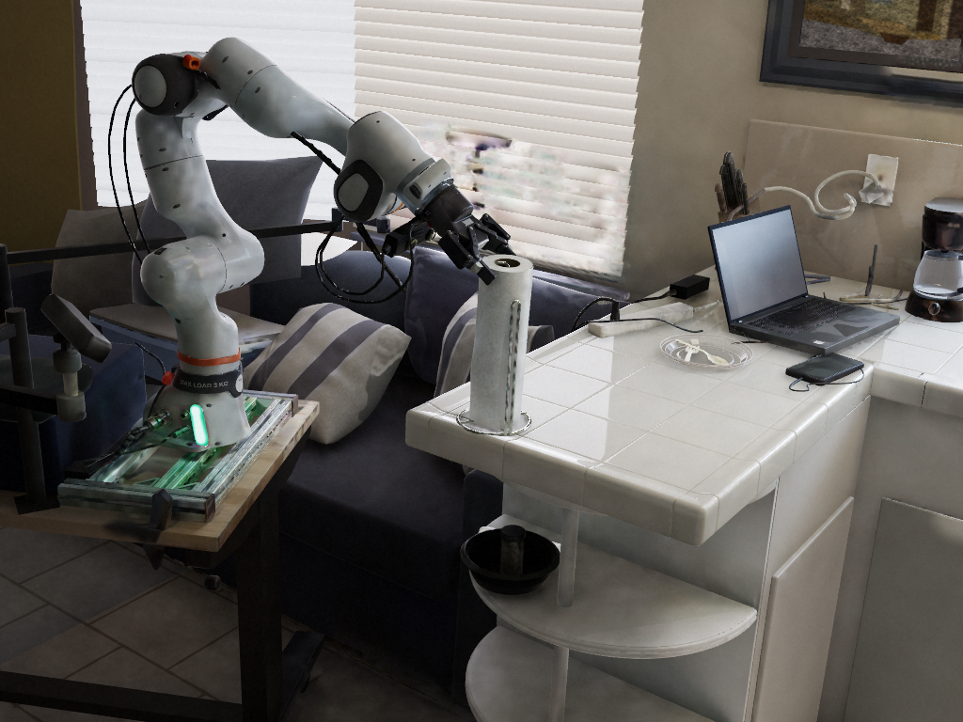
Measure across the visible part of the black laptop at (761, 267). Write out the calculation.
Physical size ≈ 37.1 cm
Edges: (718, 223), (842, 348)
Size in pixels = √((842 - 718)² + (348 - 223)²) = 176 px
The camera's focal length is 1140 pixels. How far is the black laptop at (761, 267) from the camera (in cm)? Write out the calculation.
Distance from the camera = focal length × physical size / size in pixels = 1140 × 37.1 / 176 = 240.3 cm
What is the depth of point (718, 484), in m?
1.754
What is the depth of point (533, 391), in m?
2.092
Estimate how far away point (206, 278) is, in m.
2.036
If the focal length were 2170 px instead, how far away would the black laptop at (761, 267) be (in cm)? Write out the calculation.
Distance from the camera = focal length × physical size / size in pixels = 2170 × 37.1 / 176 = 457.4 cm
